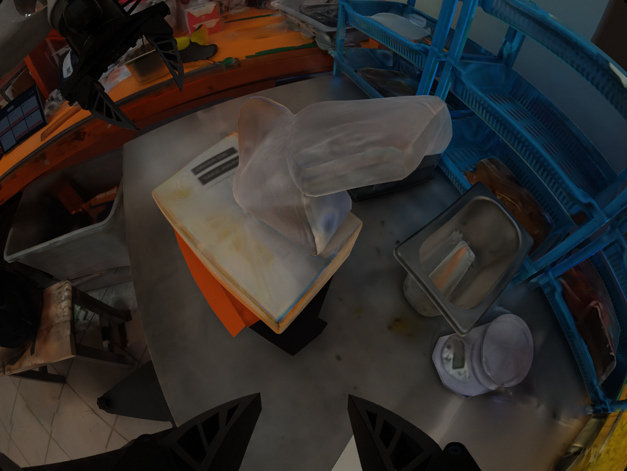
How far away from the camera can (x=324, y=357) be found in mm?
285

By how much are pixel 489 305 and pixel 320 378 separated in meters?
0.198

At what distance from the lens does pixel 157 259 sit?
335 millimetres

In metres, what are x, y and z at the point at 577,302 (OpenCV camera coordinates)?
(0.409, 0.104, 0.262)

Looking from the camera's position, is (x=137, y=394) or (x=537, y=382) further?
(x=137, y=394)

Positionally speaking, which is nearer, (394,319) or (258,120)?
(258,120)

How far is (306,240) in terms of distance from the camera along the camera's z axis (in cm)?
19.1

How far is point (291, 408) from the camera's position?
25.5 centimetres

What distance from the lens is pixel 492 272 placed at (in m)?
0.273

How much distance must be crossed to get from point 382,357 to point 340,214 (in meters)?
0.193

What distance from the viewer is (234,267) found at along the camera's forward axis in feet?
0.641

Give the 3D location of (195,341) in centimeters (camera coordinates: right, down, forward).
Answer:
(-14.2, 12.8, 28.6)

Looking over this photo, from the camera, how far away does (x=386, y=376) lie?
0.903ft

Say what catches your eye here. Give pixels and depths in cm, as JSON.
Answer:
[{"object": "grey storage bin", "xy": [91, 245], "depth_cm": 84.5}, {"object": "white round scale", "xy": [512, 344], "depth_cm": 25.9}, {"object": "wooden stool", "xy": [51, 328], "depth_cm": 59.0}, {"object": "blue rack", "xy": [517, 166], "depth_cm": 41.0}, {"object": "small steel tub", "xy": [461, 280], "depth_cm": 33.3}]

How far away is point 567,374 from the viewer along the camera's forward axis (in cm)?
25.3

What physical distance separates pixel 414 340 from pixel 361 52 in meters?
0.635

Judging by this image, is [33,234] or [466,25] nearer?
[466,25]

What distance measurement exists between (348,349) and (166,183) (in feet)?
0.878
